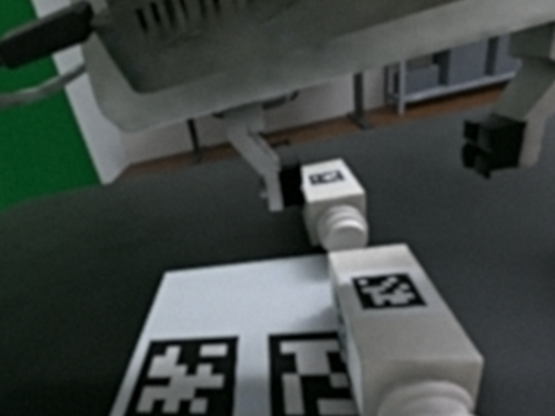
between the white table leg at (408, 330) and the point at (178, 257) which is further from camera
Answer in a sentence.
The point at (178, 257) is further away.
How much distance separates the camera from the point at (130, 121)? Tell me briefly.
Estimated at 12.2 cm.
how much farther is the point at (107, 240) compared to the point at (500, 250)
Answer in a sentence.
The gap is 6.8 cm.
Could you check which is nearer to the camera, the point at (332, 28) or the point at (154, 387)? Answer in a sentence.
The point at (332, 28) is nearer the lens.
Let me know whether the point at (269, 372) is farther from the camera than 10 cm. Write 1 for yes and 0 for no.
1
